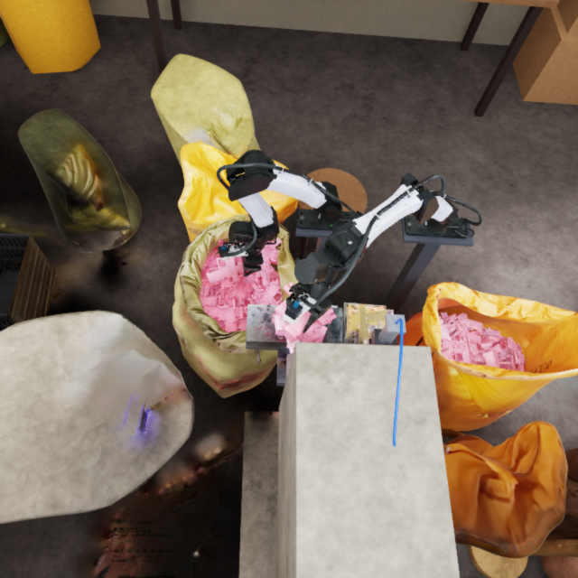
camera depth of the green sack at pixel [73, 193] ... 6.7 feet.
depth diff the pink plastic toy at pixel [463, 350] - the surface at [172, 384] ... 1.3 feet.
the surface at [396, 214] distance from lens ... 3.8 feet.
point-to-point distance the surface at [123, 539]–the green sack at pixel [73, 193] ... 4.5 feet.
the surface at [316, 275] vs the surface at [58, 389] nearer ... The surface at [316, 275].
front-most of the surface at [232, 284], the surface at [63, 190] ... The surface at [232, 284].
sensor-to-surface at [123, 539] distance ... 6.2 feet.
